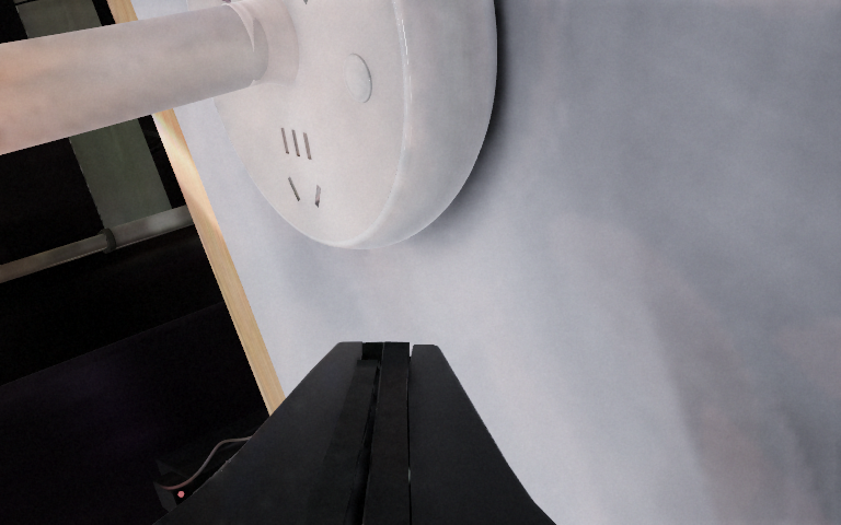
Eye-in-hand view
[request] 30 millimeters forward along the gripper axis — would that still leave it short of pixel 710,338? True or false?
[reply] true
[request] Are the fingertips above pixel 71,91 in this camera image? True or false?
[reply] false
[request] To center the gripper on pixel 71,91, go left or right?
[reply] left
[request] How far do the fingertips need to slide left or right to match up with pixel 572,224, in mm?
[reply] right by 39 millimeters
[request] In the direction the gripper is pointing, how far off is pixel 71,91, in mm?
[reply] roughly 95 millimeters
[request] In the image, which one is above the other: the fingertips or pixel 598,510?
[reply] the fingertips
